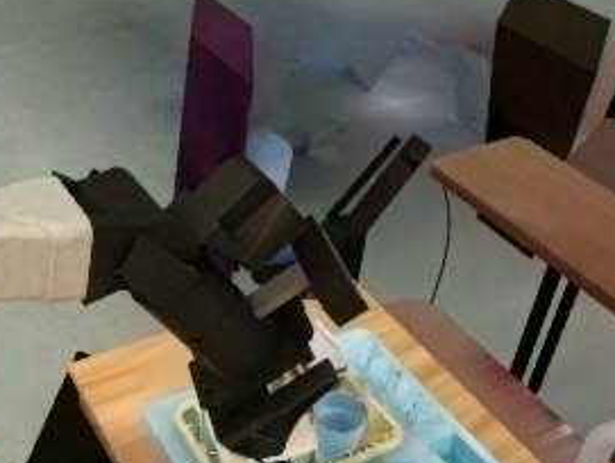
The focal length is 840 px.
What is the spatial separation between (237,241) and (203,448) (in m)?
0.267

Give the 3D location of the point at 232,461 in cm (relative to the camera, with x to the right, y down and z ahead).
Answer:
(-5.9, 18.3, 64.9)

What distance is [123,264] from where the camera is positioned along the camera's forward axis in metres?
0.483

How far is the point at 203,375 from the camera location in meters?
0.635

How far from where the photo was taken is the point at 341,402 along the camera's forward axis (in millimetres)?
766

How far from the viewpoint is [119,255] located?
0.487 metres

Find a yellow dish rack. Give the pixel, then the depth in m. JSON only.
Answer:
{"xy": [386, 430], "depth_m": 0.789}

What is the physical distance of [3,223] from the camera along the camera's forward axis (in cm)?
44.6

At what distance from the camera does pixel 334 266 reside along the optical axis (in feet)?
1.916

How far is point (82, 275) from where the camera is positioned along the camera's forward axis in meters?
0.476

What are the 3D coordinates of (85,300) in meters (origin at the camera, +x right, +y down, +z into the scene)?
(-0.133, 0.041, 0.487)

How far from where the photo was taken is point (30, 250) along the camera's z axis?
0.454 m

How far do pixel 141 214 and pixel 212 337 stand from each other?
0.387 ft
